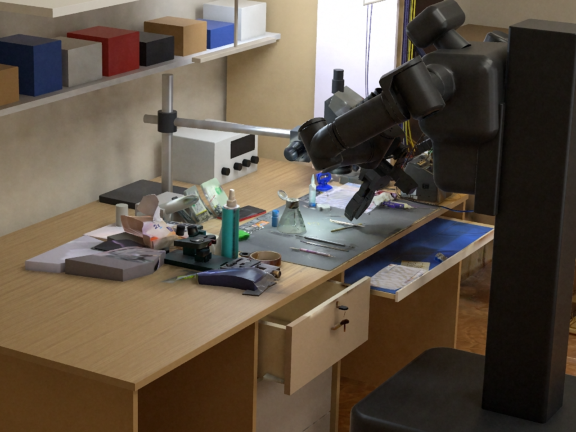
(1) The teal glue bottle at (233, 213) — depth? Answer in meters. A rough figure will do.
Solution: 3.8
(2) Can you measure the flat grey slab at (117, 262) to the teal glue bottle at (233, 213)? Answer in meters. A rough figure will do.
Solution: 0.3
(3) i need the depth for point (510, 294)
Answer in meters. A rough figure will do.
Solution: 3.7
